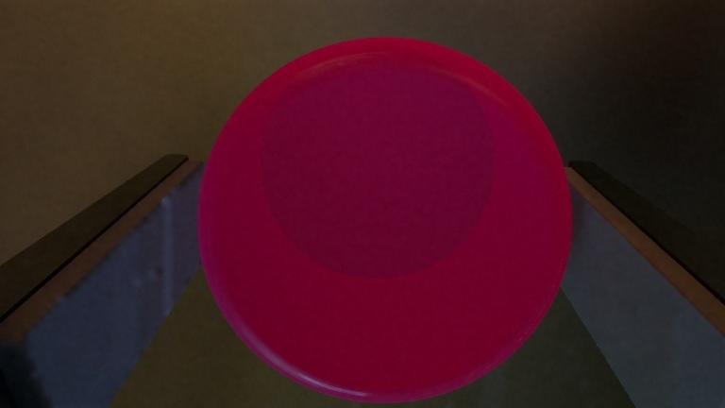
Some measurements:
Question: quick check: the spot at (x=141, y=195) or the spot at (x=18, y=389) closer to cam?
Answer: the spot at (x=18, y=389)

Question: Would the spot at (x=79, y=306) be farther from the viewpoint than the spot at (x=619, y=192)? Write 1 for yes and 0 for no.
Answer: 0

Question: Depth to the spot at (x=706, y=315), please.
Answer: 4.4 cm

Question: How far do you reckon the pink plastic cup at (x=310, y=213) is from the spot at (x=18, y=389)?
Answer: 3.8 cm

